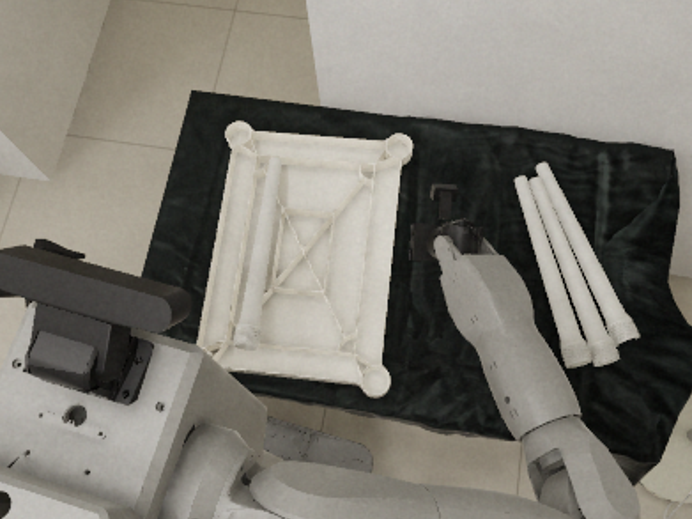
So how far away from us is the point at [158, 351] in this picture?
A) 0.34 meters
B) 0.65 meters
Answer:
B)
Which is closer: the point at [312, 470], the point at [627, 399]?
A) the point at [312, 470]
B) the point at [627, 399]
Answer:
A)
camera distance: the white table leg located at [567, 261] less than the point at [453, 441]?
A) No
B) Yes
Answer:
B)
